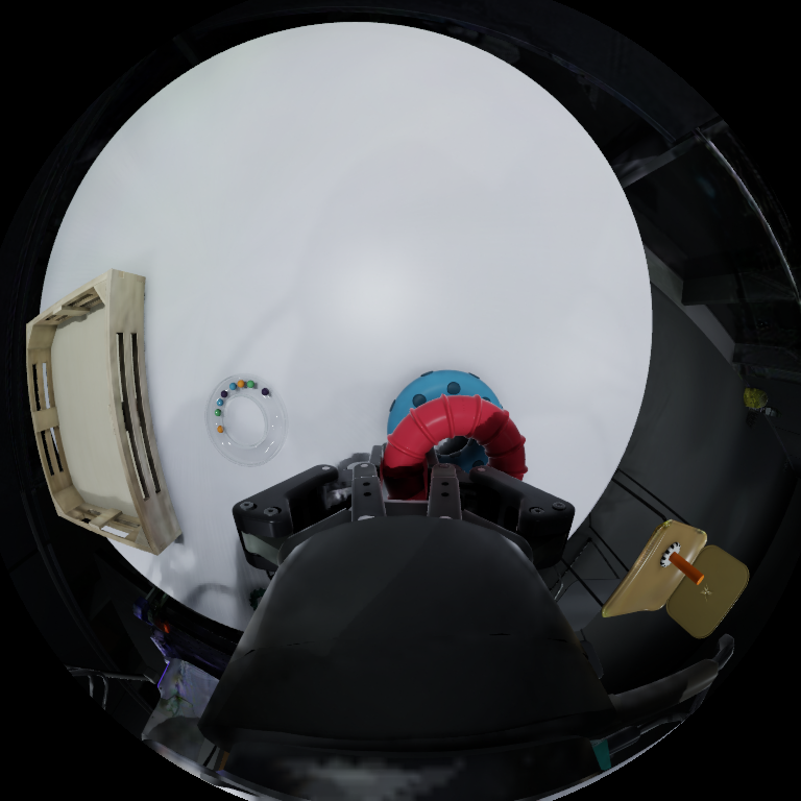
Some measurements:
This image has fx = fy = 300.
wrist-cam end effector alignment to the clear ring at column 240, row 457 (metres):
0.141 to the left, 0.013 down
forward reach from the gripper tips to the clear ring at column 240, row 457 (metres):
0.033
